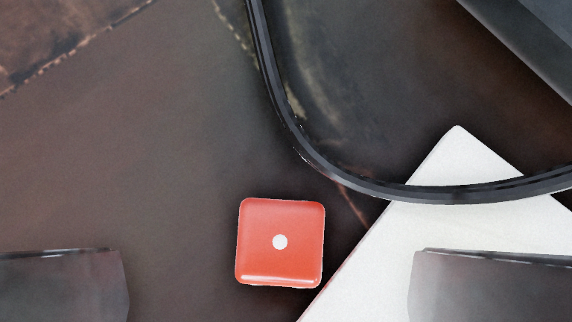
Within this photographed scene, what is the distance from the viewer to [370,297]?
0.121 meters

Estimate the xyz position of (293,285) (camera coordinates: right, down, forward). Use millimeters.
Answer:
(1, 21, 116)

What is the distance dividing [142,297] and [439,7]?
0.268 feet

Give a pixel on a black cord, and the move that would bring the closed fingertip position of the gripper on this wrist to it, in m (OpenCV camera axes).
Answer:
(268,64), offset (-0.001, -0.035, 0.028)

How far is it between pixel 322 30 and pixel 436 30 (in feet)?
0.074

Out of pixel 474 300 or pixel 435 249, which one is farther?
pixel 435 249

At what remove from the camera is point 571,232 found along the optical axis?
12.2 centimetres

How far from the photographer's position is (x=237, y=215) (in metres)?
0.133

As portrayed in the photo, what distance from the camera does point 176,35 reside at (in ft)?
0.454

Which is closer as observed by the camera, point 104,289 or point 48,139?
point 104,289

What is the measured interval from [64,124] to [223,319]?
0.162ft

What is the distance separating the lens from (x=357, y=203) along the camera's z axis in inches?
5.23

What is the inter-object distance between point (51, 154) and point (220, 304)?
0.044 meters

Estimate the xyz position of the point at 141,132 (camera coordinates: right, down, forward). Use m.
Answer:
(-0.028, -0.006, 0.135)

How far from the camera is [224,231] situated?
5.20 inches

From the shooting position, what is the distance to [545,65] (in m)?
0.122

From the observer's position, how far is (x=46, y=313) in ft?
0.234

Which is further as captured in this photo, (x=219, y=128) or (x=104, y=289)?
(x=219, y=128)
